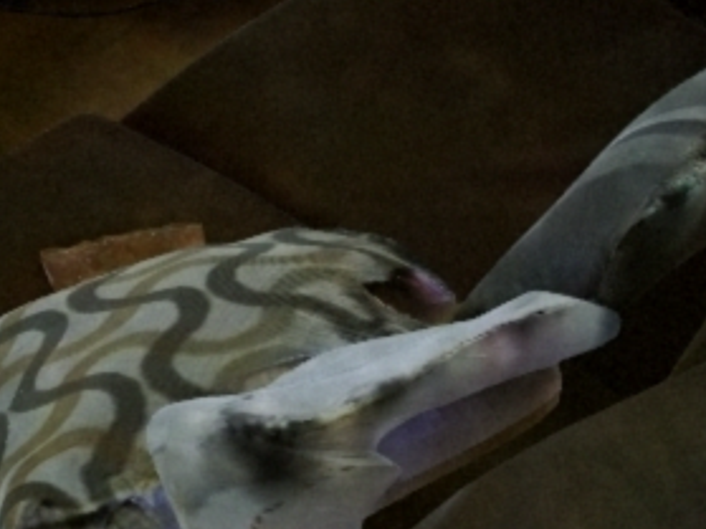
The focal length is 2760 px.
Input: Tell me the distance between the camera and point (671, 370). (Unit: centimeters)
Output: 230
Input: Checking: how far is the white crumpled cloth seen at (234, 472) from point (178, 125) (centimeters)?
Output: 80
Input: From this vantage point, how far off is the white crumpled cloth seen at (234, 472) (centimeters)?
Output: 175
Input: How far is point (115, 21) beyond point (84, 160) as seen from the camera (centimeters)?
Output: 87
Input: Is point (178, 125) nearer the camera than point (282, 261) is? Reply YES or NO.
Output: NO
